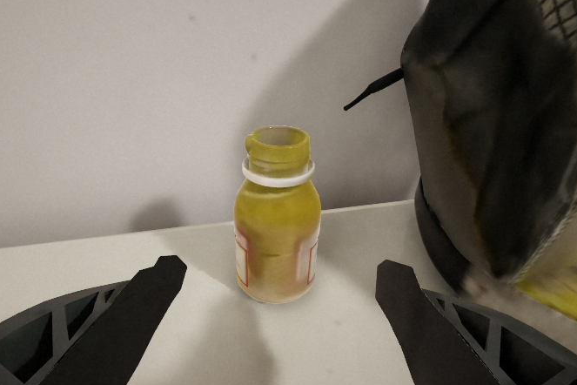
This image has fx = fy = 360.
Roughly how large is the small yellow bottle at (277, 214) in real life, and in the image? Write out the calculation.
Physical size: about 8.4 cm
Edge pixels: (277, 125), (277, 303)
Size in pixels = 303 - 125 = 178 px
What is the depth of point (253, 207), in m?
0.15
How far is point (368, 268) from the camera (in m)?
0.20
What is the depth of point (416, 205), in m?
0.23
